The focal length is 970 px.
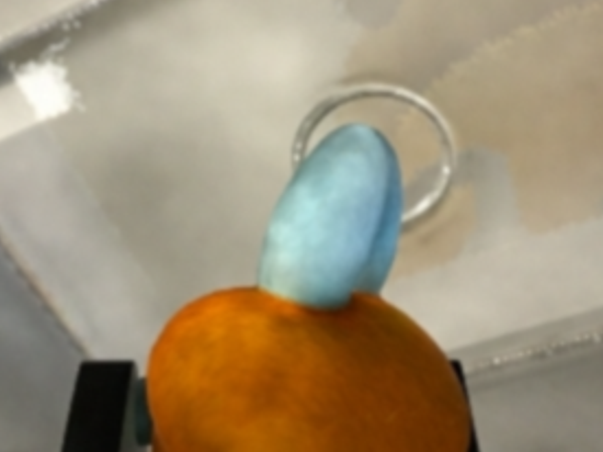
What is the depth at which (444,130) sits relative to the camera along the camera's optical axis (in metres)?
0.241

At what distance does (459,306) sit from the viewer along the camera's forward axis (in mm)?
270

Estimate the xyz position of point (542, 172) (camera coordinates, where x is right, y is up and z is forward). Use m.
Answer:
(0.060, 0.013, 0.246)

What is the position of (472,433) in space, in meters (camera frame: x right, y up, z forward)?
(0.020, -0.024, 0.113)

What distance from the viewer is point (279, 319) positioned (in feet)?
0.339

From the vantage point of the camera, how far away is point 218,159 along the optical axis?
25.3cm

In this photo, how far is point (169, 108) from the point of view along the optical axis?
246 mm

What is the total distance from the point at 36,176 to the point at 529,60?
130 mm

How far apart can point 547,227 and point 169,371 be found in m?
0.172

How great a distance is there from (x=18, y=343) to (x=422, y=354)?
0.603 feet

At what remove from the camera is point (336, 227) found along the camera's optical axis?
0.105 m

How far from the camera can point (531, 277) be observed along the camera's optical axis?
262mm

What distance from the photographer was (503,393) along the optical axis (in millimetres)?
270

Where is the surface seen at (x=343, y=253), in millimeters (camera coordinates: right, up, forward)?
(4, -3, 106)

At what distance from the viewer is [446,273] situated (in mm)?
264

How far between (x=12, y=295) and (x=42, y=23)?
0.421ft
